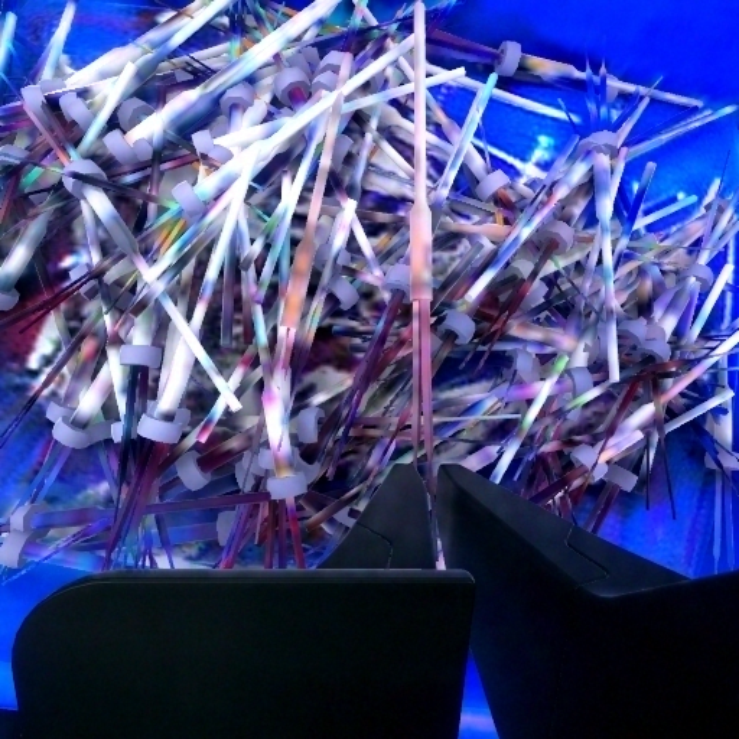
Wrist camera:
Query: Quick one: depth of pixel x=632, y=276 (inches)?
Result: about 6.4 in
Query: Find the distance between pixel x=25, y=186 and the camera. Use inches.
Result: about 5.6 in
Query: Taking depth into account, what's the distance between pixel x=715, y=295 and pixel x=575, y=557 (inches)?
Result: about 4.9 in
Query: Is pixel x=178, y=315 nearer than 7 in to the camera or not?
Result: yes
